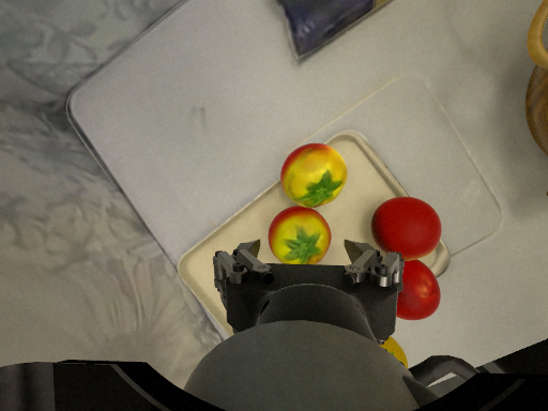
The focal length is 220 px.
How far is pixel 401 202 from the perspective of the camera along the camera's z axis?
230 mm

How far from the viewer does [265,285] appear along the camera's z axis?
118mm

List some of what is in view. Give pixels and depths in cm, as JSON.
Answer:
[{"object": "red yellow tomato", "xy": [305, 246], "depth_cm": 23.6}]

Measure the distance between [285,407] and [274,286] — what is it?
87mm

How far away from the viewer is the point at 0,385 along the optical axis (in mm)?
12

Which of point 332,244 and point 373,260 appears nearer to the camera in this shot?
point 373,260

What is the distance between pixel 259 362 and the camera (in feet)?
0.130

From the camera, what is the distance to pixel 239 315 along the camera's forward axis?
114 mm

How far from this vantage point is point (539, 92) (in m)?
0.217

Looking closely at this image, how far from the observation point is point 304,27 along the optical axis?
243 mm

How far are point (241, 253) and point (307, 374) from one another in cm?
11.8

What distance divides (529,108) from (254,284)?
0.355 meters

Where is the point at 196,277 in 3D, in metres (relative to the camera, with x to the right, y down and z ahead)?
(-0.111, 0.104, 0.316)

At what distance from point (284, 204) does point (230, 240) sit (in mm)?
89

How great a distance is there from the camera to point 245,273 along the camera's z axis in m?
0.121

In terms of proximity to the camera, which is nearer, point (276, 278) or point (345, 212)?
point (276, 278)

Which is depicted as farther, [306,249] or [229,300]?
[306,249]

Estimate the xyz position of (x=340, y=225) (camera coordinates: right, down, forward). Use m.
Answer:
(0.088, 0.026, 0.288)
